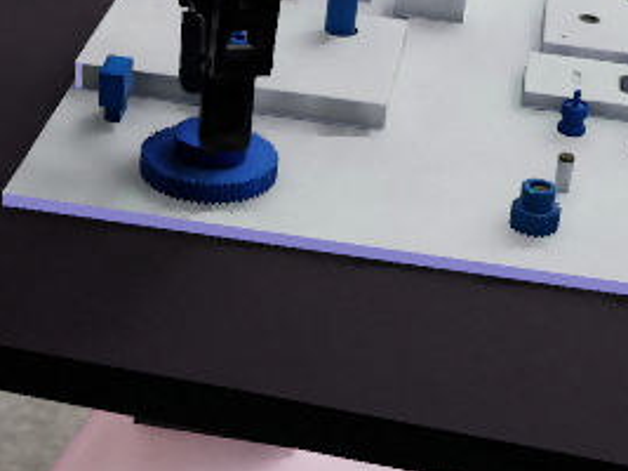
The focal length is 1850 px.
Query: Range to the blue small block located at (114,67) in mm? Format: JSON
Result: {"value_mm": 862}
Query: How far does the camera sit from point (238,392) in mm? Format: JSON
Result: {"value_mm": 700}
Query: Which one is closer up, the large blue round gear located at (186,163) or the blue cylinder located at (344,24)? Format: JSON
Result: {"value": "large blue round gear"}
Query: what is distance between the small blue gear located at (525,215) and the blue small block located at (114,67)
I need it in mm. Format: JSON
Result: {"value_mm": 206}
Query: Checking: how far is the large blue round gear located at (186,163) from the blue cylinder located at (344,24) in mm? Format: JSON
Result: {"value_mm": 163}
